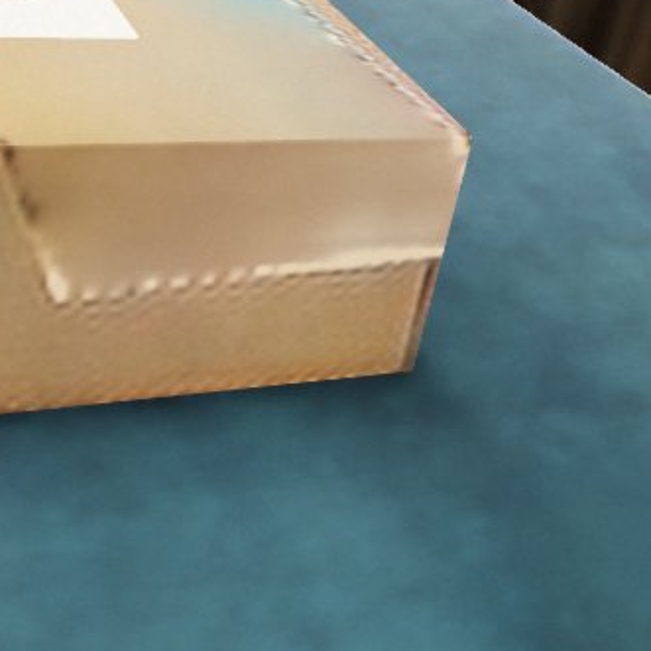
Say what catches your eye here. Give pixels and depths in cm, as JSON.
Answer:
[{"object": "brown cardboard box", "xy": [40, 215], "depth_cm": 26.5}]

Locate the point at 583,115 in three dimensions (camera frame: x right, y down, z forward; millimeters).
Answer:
(83, -67, 476)

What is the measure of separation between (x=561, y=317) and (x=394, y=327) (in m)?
0.06

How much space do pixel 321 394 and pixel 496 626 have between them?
0.07 metres

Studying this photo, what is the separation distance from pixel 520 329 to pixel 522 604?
0.317 ft

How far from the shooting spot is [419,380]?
1.076 ft

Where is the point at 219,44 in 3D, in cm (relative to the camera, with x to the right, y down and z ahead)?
(-2.2, -5.9, 31.1)

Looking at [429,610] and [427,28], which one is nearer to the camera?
[429,610]

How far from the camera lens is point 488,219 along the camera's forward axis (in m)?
0.40

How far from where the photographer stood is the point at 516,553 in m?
0.29

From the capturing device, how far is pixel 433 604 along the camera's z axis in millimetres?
269

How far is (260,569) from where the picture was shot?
26.6 centimetres

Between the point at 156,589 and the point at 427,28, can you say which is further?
the point at 427,28

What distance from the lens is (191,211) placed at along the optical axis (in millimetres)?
279

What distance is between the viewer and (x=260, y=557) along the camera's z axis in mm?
269

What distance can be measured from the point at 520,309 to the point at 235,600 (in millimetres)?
133

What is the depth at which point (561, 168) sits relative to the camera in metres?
0.44

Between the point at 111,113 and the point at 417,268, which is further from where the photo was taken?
the point at 417,268
